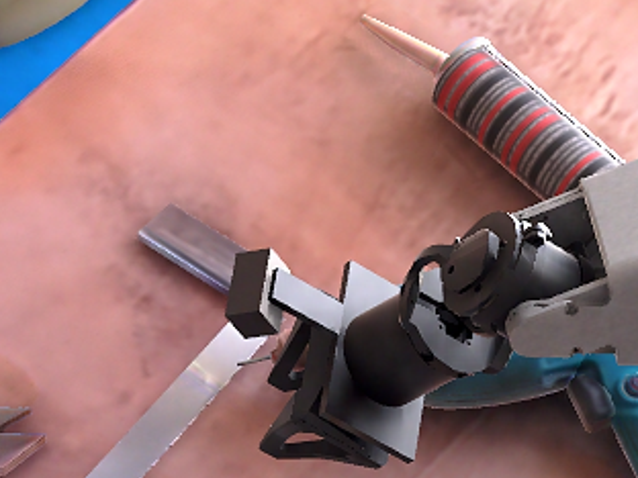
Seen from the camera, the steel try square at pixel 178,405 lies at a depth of 2.4 meters.
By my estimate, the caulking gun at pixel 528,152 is 2.4 meters from the camera.
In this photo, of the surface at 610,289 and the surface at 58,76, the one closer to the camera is the surface at 610,289.
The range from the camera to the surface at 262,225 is 2.4 meters.
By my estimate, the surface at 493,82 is 2.4 meters from the camera.
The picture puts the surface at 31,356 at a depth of 2.4 meters.
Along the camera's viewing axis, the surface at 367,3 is 2.5 meters out.
